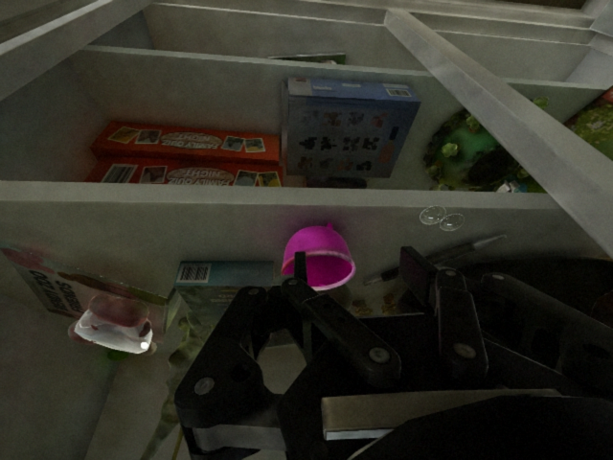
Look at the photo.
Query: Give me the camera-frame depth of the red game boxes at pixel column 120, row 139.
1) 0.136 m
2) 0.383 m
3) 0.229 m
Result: 2
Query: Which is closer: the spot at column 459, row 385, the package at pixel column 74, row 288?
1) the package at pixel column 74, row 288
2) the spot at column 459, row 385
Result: 2
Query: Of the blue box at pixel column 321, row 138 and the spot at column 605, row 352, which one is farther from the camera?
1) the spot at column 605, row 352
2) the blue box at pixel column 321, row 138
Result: 2
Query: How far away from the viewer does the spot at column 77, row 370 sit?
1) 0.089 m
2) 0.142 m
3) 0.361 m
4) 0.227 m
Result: 3
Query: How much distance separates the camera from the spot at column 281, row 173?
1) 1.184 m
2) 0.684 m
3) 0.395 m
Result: 3
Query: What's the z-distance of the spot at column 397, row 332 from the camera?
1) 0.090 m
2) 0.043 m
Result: 1
